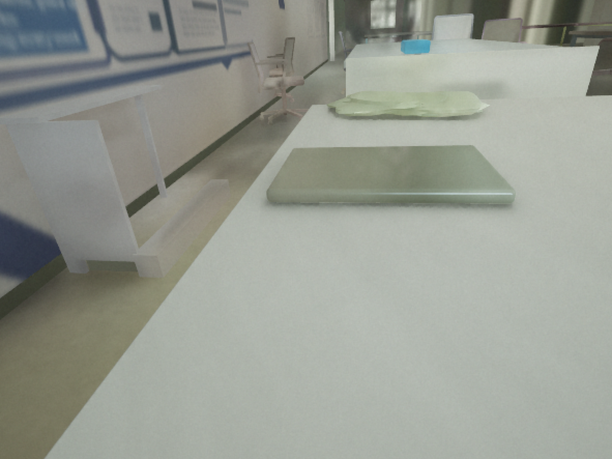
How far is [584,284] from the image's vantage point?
195 mm

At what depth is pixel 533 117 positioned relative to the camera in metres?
0.535

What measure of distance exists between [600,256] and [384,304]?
0.138m

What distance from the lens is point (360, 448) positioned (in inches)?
4.94

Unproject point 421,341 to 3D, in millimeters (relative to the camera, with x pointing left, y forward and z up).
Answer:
(-53, 166, -51)

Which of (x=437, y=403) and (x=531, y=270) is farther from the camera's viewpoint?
(x=531, y=270)

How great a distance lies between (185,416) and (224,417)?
1.5 centimetres

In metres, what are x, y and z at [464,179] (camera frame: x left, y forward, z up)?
(-0.131, 0.301, 0.041)

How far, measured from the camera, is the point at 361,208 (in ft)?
0.965

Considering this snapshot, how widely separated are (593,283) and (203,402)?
0.205 metres

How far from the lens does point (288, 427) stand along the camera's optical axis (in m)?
0.134

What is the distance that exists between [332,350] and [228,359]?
0.154ft

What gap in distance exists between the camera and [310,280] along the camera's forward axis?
21.3 centimetres

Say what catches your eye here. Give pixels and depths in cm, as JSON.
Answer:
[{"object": "flat grey-green slab", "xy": [415, 167], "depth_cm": 33.5}, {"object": "pale green cloth", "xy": [461, 105], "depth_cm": 55.7}]

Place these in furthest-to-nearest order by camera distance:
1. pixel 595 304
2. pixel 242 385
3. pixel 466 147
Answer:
1. pixel 466 147
2. pixel 595 304
3. pixel 242 385

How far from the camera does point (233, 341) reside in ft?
0.569

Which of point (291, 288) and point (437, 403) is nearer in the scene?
point (437, 403)

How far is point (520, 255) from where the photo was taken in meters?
0.223
